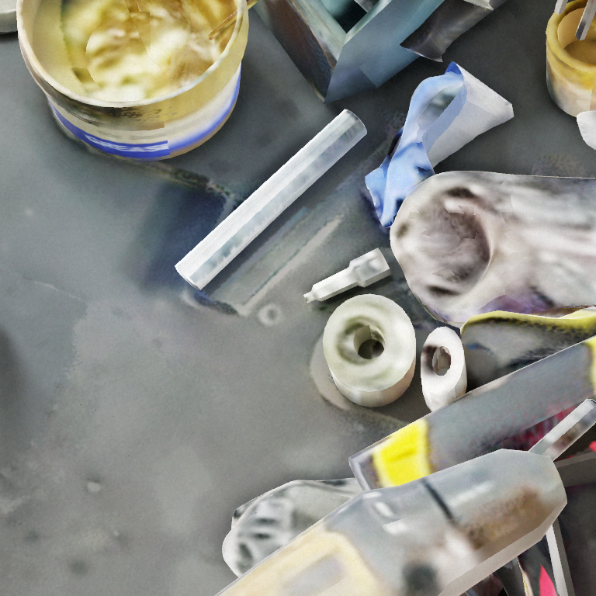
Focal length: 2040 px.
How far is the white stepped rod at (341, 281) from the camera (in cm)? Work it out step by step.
Real size ≈ 4.7 cm
Edges: (305, 300), (385, 260)
Size in pixels = √((385 − 305)² + (300 − 260)²) = 89 px
Distance from the camera = focal length × real size / size in pixels = 2040 × 4.7 / 89 = 107.7 cm
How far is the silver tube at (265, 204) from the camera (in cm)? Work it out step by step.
Real size ≈ 13.0 cm
Edges: (185, 280), (358, 117)
Size in pixels = √((358 − 185)² + (280 − 117)²) = 238 px
Distance from the camera = focal length × real size / size in pixels = 2040 × 13.0 / 238 = 111.4 cm
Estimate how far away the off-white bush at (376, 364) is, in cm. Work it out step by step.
Real size ≈ 5.8 cm
Edges: (352, 297), (391, 402)
Size in pixels = √((391 − 352)² + (402 − 297)²) = 112 px
Distance from the camera = focal length × real size / size in pixels = 2040 × 5.8 / 112 = 105.6 cm
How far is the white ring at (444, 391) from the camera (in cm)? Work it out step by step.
Real size ≈ 2.2 cm
Edges: (420, 371), (465, 366)
Size in pixels = √((465 − 420)² + (371 − 366)²) = 45 px
Distance from the camera = focal length × real size / size in pixels = 2040 × 2.2 / 45 = 99.7 cm
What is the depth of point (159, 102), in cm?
104.6
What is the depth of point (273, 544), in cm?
101.1
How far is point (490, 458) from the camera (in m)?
0.831
